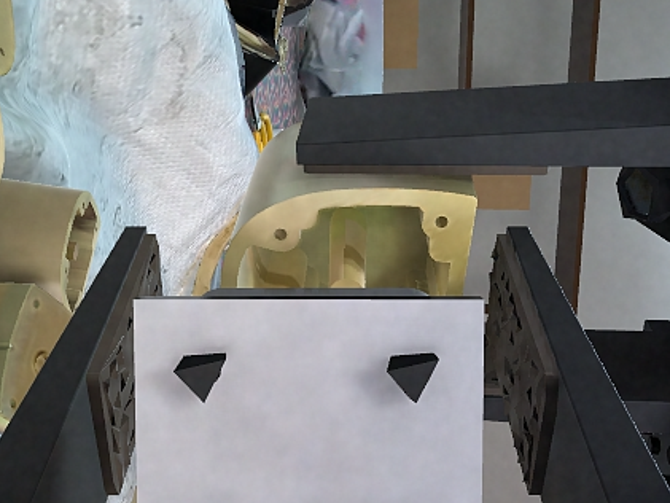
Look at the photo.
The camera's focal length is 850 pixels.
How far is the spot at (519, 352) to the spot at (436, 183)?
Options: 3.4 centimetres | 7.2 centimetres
3.4 centimetres
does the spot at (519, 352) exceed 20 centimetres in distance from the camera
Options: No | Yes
No
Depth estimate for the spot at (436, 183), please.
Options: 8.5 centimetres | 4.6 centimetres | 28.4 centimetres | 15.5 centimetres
15.5 centimetres
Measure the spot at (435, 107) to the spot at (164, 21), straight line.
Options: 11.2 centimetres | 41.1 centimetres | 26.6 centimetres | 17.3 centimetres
26.6 centimetres
